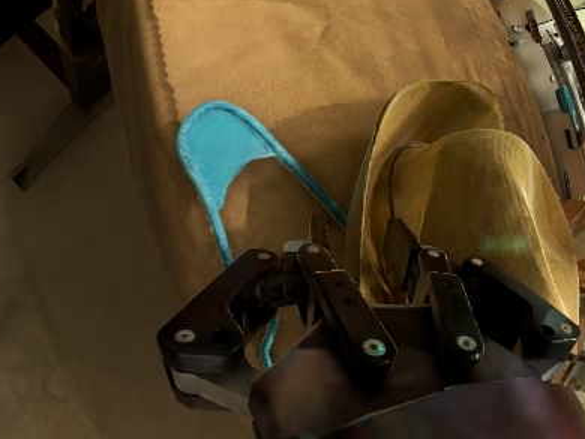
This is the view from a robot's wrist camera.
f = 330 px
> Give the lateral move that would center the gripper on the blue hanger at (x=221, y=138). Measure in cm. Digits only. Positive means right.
-7.0
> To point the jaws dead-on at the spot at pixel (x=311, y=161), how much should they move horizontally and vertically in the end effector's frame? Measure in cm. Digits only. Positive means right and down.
[-2.0, -2.2]
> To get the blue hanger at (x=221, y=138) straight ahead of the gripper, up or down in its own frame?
up
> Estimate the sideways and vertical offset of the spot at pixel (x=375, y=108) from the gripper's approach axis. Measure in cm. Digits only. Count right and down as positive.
[+3.6, -5.7]
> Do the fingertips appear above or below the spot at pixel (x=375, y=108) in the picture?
below
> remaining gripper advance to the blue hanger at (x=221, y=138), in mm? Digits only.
19
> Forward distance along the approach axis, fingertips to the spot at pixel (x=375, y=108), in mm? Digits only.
122
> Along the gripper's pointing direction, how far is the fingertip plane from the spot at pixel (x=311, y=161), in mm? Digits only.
70
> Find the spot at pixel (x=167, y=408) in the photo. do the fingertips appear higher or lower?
higher
